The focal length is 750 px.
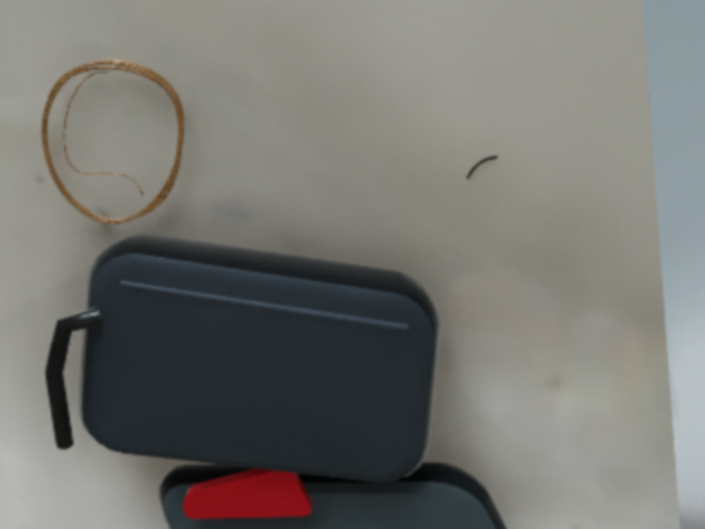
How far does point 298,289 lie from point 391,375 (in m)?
0.02

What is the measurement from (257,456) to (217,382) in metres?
0.02

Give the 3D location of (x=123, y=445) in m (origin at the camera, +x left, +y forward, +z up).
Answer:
(0.042, 0.137, -0.033)

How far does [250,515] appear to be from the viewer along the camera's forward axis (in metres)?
0.14

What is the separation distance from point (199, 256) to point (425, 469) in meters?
0.06

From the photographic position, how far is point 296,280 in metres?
0.13

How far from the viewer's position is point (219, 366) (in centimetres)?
13.4

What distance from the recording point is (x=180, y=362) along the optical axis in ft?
0.44

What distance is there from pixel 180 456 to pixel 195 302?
31 mm

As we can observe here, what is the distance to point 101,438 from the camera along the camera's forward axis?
13.7cm

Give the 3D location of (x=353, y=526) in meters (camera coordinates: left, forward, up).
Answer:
(0.000, 0.148, -0.052)

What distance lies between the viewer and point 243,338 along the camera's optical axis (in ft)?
0.43

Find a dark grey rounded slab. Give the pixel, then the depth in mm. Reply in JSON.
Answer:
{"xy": [331, 528], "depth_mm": 148}

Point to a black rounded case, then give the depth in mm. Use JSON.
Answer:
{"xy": [325, 348], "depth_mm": 134}

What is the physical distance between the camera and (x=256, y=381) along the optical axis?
0.442ft

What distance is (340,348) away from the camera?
0.438ft
